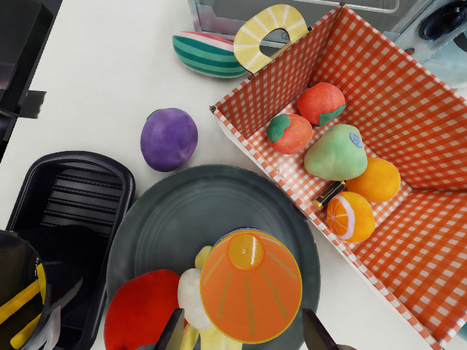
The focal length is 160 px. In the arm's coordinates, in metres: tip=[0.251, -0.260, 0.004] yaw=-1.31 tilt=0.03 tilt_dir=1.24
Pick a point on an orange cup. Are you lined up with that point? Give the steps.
Orange cup: at (249, 310)
Where the gripper would land: (240, 272)
Offset right in the picture ≈ 0.008 m
Offset up in the picture ≈ -0.010 m
Picture right, in the arm's axes = (cos(yaw), sin(yaw)) = (cos(-1.31), sin(-1.31)) = (0.258, -0.966)
Picture up, in the arm's axes = (-sin(yaw), cos(yaw)) = (0.966, 0.258)
Move = offset right · picture right + offset up · picture up = 0.008 · (0.258, -0.966) + (-0.010) · (0.966, 0.258) = (-0.008, -0.010) m
New position = tip + move = (0.251, -0.260) + (-0.008, -0.010) = (0.243, -0.270) m
Length of the move = √((-0.008)² + (-0.010)²) = 0.013 m
Lined up (within 0.02 m)? 0.013 < 0.02, so yes
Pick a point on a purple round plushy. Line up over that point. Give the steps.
Purple round plushy: at (179, 133)
Where the gripper would land: (240, 272)
Offset right in the picture ≈ -0.074 m
Offset up in the picture ≈ 0.165 m
Picture right, in the arm's axes = (cos(yaw), sin(yaw)) = (cos(-1.31), sin(-1.31)) = (0.258, -0.966)
Picture up, in the arm's axes = (-sin(yaw), cos(yaw)) = (0.966, 0.258)
Move = offset right · picture right + offset up · picture up = -0.074 · (0.258, -0.966) + 0.165 · (0.966, 0.258) = (0.140, 0.114) m
New position = tip + move = (0.251, -0.260) + (0.140, 0.114) = (0.391, -0.146) m
Length of the move = √(0.140² + 0.114²) = 0.181 m
Lined up to begin with (within 0.02 m)? 0.181 ≥ 0.02, so no
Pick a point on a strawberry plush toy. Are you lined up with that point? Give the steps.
Strawberry plush toy: at (322, 103)
Where the gripper would land: (240, 272)
Offset right in the picture ≈ 0.100 m
Offset up in the picture ≈ 0.204 m
Picture right, in the arm's axes = (cos(yaw), sin(yaw)) = (cos(-1.31), sin(-1.31)) = (0.258, -0.966)
Picture up, in the arm's axes = (-sin(yaw), cos(yaw)) = (0.966, 0.258)
Move = offset right · picture right + offset up · picture up = 0.100 · (0.258, -0.966) + 0.204 · (0.966, 0.258) = (0.223, -0.044) m
New position = tip + move = (0.251, -0.260) + (0.223, -0.044) = (0.474, -0.304) m
Length of the move = √(0.223² + (-0.044)²) = 0.227 m
Lined up (within 0.02 m)? 0.227 ≥ 0.02, so no
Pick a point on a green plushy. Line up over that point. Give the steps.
Green plushy: at (341, 155)
Where the gripper would land: (240, 272)
Offset right in the picture ≈ 0.108 m
Offset up in the picture ≈ 0.135 m
Picture right, in the arm's axes = (cos(yaw), sin(yaw)) = (cos(-1.31), sin(-1.31)) = (0.258, -0.966)
Picture up, in the arm's axes = (-sin(yaw), cos(yaw)) = (0.966, 0.258)
Move = offset right · picture right + offset up · picture up = 0.108 · (0.258, -0.966) + 0.135 · (0.966, 0.258) = (0.158, -0.069) m
New position = tip + move = (0.251, -0.260) + (0.158, -0.069) = (0.409, -0.329) m
Length of the move = √(0.158² + (-0.069)²) = 0.172 m
Lined up to begin with (within 0.02 m)? 0.172 ≥ 0.02, so no
